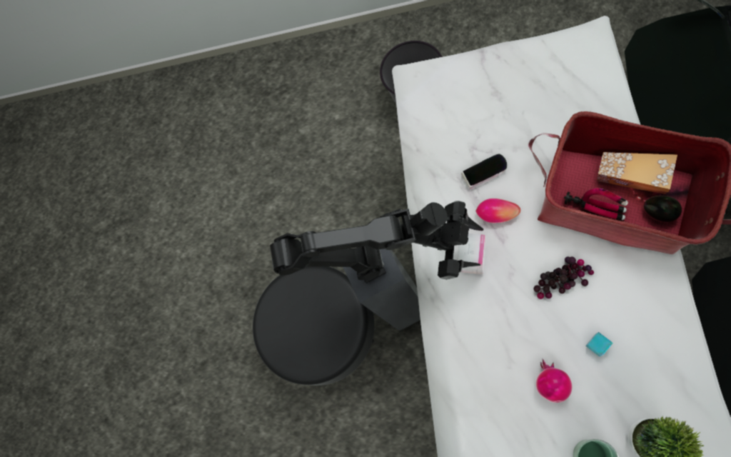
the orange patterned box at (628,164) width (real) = 0.09 meters
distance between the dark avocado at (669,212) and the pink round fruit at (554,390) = 0.52 meters
